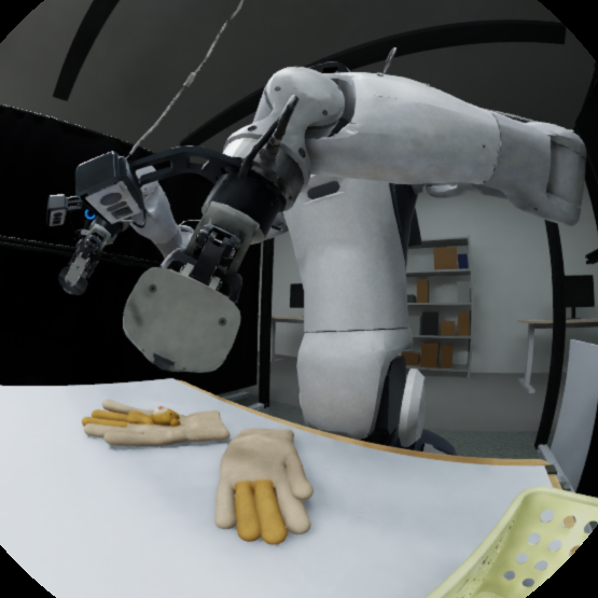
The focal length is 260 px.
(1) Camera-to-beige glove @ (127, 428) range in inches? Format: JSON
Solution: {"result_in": 10.0}
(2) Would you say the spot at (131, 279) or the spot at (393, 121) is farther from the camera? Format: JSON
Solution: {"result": "spot at (131, 279)"}
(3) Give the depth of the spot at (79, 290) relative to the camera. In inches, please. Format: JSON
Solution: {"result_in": 14.1}
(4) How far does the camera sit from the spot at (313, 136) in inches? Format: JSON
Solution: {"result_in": 8.0}
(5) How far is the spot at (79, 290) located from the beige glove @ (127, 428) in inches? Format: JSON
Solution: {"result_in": 10.7}
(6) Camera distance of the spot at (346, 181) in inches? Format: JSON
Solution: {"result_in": 17.5}
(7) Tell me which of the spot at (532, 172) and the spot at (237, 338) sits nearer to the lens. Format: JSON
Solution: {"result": "spot at (532, 172)"}
